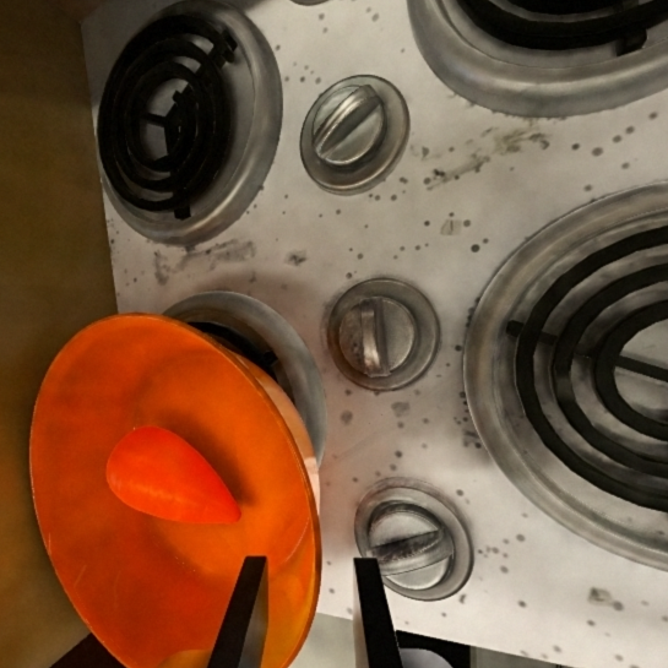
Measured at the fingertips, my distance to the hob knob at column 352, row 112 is 17 cm.
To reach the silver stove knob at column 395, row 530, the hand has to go right.
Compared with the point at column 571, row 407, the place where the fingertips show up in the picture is lower.
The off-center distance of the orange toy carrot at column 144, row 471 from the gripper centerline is 8 cm to the left.
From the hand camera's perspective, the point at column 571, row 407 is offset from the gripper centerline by 5 cm up.
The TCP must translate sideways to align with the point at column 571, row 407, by 9 cm to the right.
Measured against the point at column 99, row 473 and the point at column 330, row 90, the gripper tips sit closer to the point at column 99, row 473.
